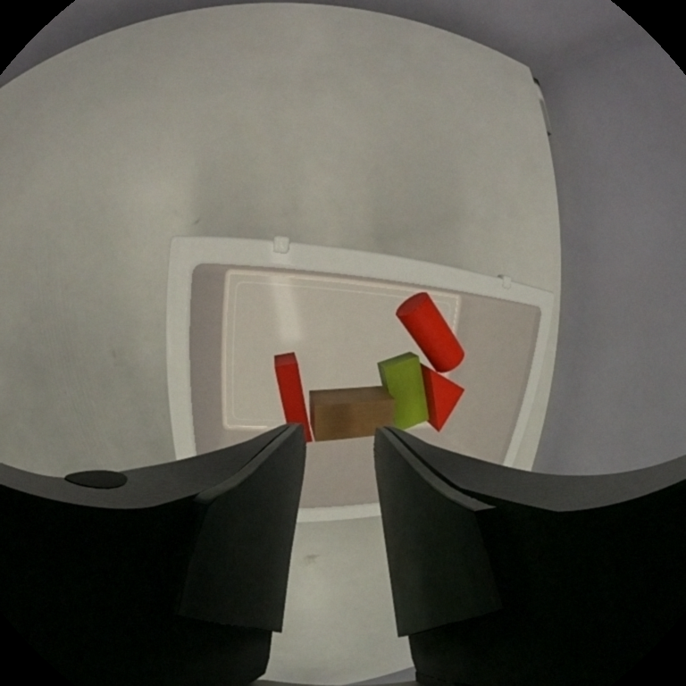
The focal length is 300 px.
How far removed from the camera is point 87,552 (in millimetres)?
12

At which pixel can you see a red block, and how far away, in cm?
[290,409], 16.6 cm

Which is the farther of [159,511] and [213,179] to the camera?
[213,179]

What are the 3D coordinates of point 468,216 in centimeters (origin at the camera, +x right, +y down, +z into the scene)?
(9.3, -9.4, 19.6)

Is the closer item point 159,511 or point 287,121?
point 159,511

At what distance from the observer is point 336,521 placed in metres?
0.226

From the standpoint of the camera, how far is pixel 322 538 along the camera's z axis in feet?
0.747

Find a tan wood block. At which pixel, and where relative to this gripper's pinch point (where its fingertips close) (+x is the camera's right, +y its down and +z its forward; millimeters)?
(330, 412), offset (-7, 14, 77)

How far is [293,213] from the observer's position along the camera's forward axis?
0.169 metres

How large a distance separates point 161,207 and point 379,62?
0.189m

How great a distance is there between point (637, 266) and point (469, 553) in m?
0.350

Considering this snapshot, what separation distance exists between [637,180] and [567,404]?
0.283m

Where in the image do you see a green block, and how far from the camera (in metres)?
(411, 396), 0.197 metres

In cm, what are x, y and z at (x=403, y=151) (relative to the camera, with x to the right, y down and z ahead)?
(4.2, -13.2, 17.5)

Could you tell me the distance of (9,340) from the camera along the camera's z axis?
130 mm

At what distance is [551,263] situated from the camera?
22.5 cm

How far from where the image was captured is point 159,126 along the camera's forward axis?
134 millimetres

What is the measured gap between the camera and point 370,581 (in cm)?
26.0

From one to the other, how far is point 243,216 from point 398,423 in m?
0.168

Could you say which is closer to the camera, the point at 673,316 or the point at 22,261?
the point at 22,261
